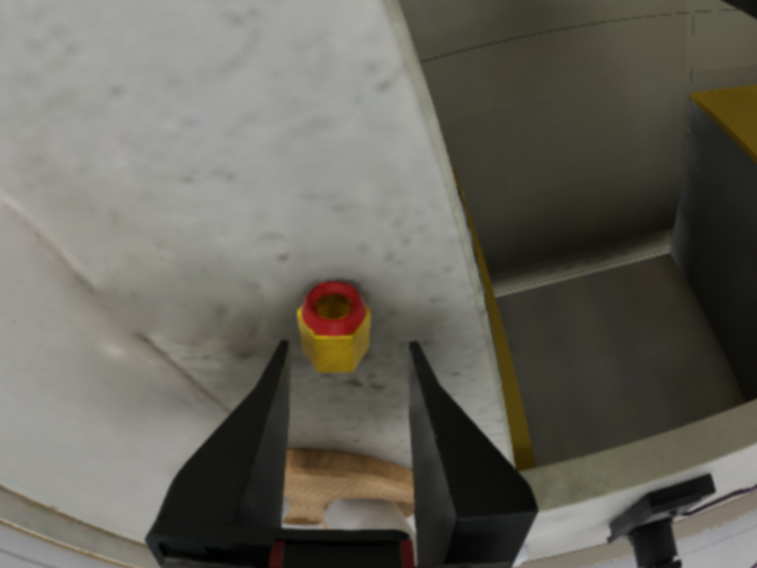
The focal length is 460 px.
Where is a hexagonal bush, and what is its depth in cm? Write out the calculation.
Position in the image: (333, 304)
Edge pixels: (333, 282), (333, 372)
Size in the image = 372 - 282 = 90 px
True size ≈ 3.2 cm
Distance = focal length · true size / size in the image = 460 · 3.2 / 90 = 16.4 cm
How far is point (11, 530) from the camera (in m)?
0.431
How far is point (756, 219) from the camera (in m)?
0.712
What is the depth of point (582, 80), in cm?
83.3
